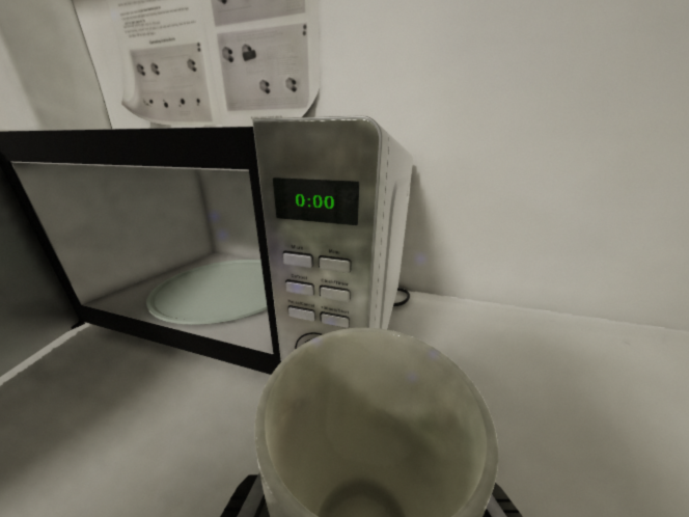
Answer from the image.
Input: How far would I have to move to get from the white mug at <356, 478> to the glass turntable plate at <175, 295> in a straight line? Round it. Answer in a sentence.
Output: In the real scene, the white mug at <356, 478> and the glass turntable plate at <175, 295> are separated by 34cm, point to point.
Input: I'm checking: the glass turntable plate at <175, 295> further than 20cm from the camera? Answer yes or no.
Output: yes
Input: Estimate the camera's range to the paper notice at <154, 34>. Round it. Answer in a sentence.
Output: From where the picture was taken, the paper notice at <154, 34> is about 48cm away.
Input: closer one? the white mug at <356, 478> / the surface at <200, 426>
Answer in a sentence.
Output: Of the white mug at <356, 478> and the surface at <200, 426>, the shallower in depth is the white mug at <356, 478>.
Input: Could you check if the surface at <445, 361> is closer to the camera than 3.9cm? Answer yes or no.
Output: no
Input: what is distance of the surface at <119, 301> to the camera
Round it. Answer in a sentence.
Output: The surface at <119, 301> has a depth from the camera of 34cm.
